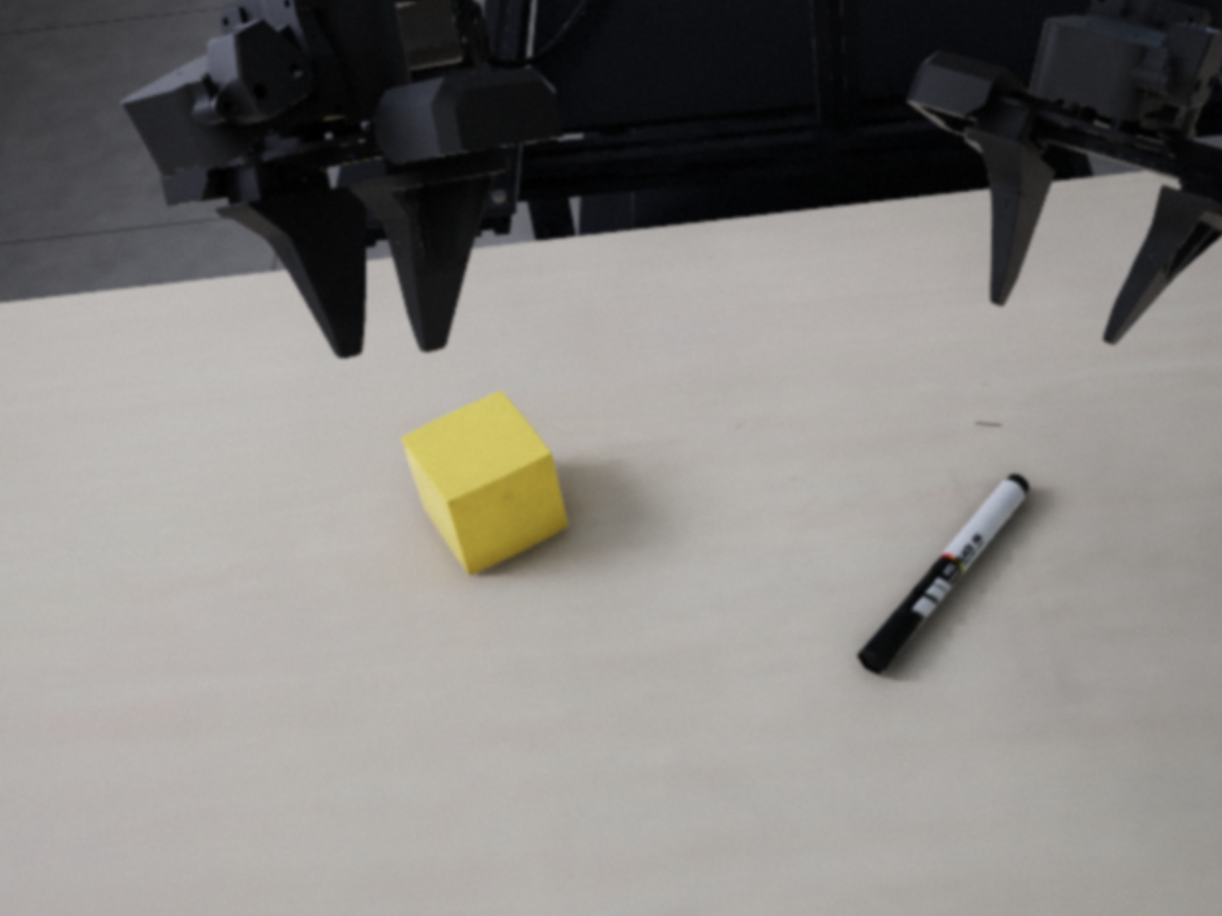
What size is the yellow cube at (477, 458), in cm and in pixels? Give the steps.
Physical size ≈ 8.3 cm
Opposite edges: (453, 410), (522, 549)
Size in pixels = √((522 − 453)² + (549 − 410)²) = 155 px
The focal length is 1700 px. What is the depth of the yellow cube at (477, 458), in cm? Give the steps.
Depth = focal length × physical size / size in pixels = 1700 × 8.3 / 155 = 91.0 cm
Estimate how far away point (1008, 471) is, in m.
0.926
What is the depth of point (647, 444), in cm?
96.5
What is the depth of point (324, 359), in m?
1.044
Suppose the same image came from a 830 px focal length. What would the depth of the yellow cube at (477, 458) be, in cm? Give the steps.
Depth = focal length × physical size / size in pixels = 830 × 8.3 / 155 = 44.4 cm
